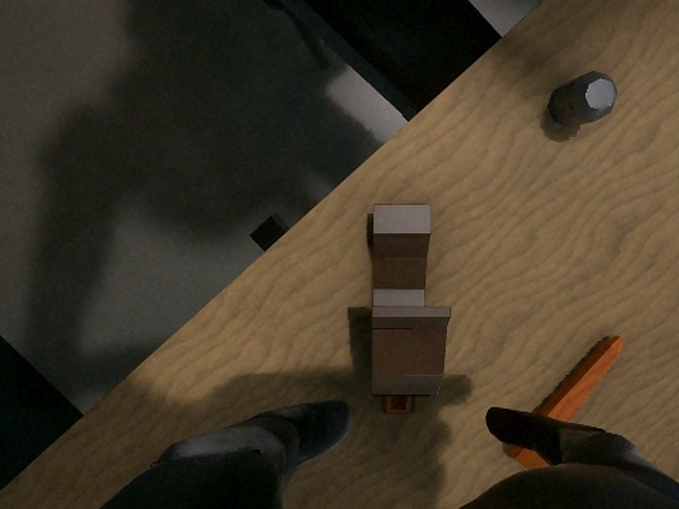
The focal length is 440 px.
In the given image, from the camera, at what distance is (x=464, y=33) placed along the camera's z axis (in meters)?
0.339

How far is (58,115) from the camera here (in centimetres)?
95.0

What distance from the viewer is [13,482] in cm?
22.5

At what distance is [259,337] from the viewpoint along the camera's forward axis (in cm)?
20.0

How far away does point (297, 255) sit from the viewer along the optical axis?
191 mm

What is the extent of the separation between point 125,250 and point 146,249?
46mm

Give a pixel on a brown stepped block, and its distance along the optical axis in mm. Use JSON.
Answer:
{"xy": [396, 282], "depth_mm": 184}

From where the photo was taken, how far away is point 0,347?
1060 mm

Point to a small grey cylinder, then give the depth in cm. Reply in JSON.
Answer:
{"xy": [597, 89], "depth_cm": 14.4}

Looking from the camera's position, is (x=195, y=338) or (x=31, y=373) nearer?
(x=195, y=338)

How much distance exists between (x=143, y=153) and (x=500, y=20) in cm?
76.1

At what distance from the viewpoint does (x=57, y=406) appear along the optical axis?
42.51 inches

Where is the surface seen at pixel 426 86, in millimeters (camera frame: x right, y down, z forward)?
(70, -134, 350)

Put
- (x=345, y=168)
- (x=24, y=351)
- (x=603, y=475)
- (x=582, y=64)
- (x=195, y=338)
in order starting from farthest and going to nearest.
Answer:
(x=24, y=351) → (x=345, y=168) → (x=195, y=338) → (x=582, y=64) → (x=603, y=475)

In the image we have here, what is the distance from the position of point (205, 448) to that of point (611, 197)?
0.174m

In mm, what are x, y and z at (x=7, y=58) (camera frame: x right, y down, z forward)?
(-651, -387, 936)

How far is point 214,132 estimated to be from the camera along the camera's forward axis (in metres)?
0.930

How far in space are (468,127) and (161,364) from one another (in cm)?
16.8

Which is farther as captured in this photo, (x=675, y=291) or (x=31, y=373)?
(x=31, y=373)
